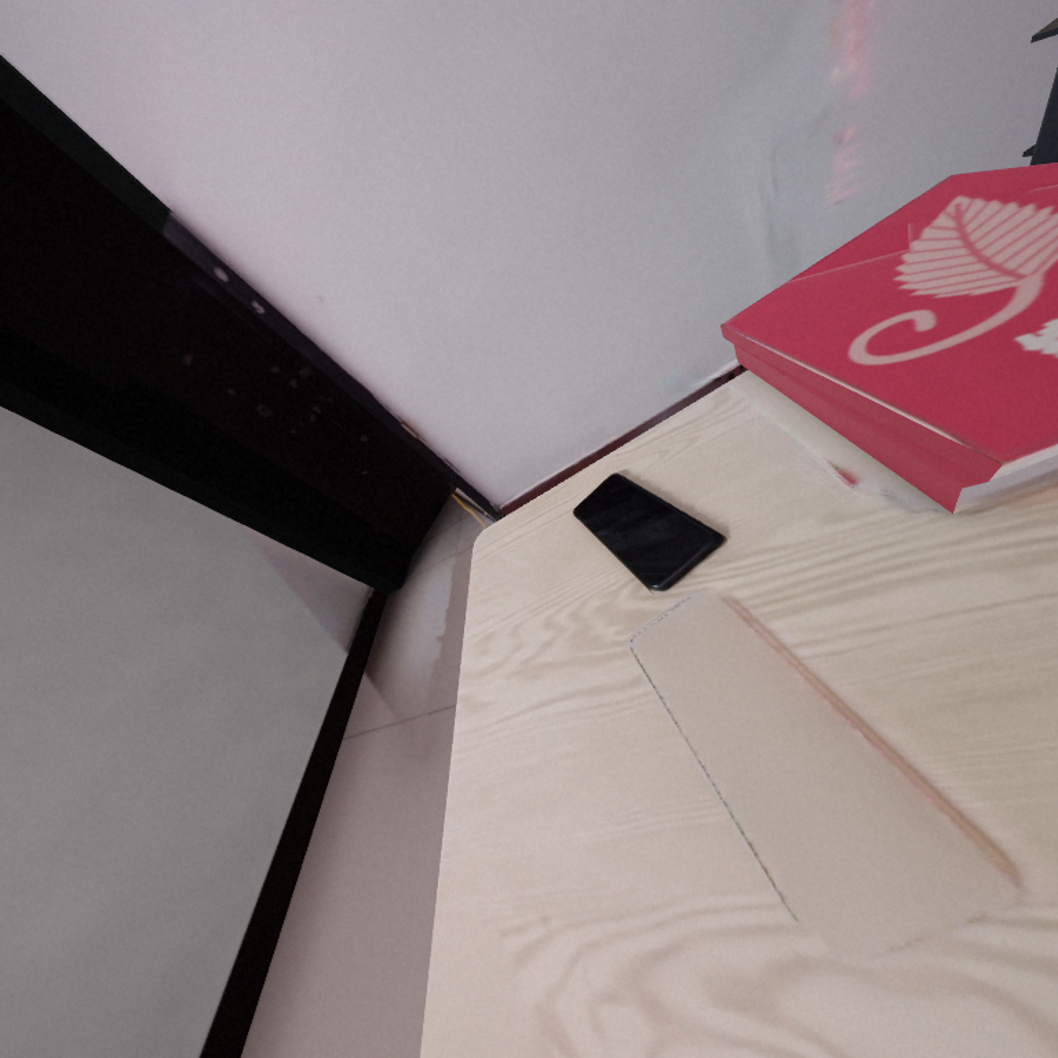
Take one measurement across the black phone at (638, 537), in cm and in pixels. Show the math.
Real size ≈ 7.9 cm
Edges: (617, 559), (672, 504)
Size in the image = √((672 - 617)² + (559 - 504)²) = 78 px
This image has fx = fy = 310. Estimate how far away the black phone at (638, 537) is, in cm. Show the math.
Depth = focal length × real size / size in the image = 310 × 7.9 / 78 = 31.4 cm
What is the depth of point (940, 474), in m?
0.192
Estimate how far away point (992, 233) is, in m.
0.231
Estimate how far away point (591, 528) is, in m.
0.373
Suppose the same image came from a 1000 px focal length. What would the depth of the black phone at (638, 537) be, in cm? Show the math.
Depth = focal length × real size / size in the image = 1000 × 7.9 / 78 = 101.3 cm
